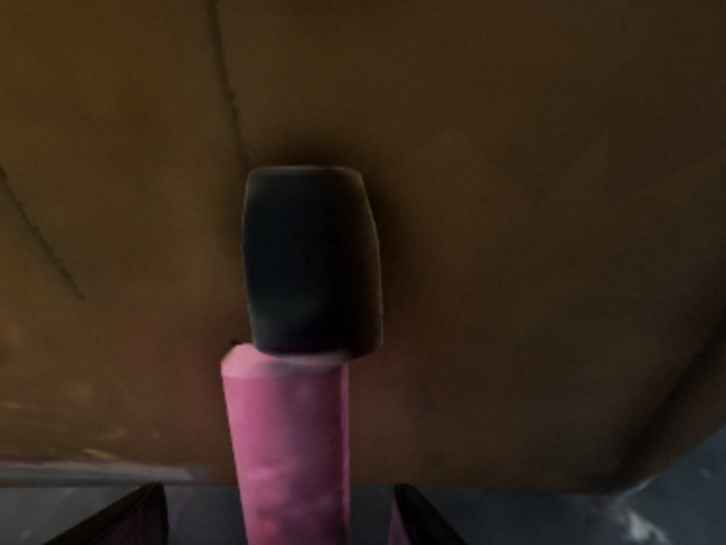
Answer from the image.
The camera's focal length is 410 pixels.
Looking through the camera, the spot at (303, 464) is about 7 centimetres away.
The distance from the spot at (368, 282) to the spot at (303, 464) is 3 centimetres.
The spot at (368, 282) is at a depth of 6 centimetres.
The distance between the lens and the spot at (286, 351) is 6 centimetres.
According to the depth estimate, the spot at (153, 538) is 7 centimetres from the camera.
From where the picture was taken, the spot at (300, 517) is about 7 centimetres away.
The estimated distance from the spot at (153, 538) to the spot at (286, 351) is 4 centimetres.
